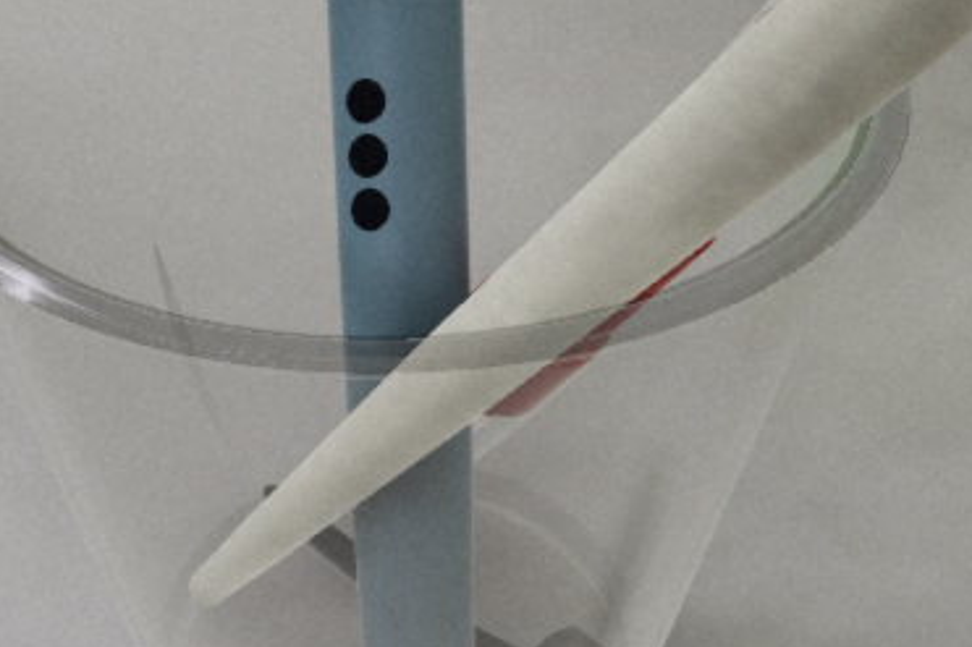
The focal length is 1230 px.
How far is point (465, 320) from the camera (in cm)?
8.6
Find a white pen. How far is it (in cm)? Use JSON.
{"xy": [823, 64], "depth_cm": 5.8}
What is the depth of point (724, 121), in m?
0.064
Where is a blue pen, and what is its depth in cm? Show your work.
Location: (412, 234)
Opposite edges: (333, 157), (466, 152)
Size in the image = √((466 - 333)² + (157 - 152)²) = 133 px
Real size ≈ 1.2 cm
Distance = focal length × real size / size in the image = 1230 × 1.2 / 133 = 11.1 cm
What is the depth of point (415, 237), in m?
0.108
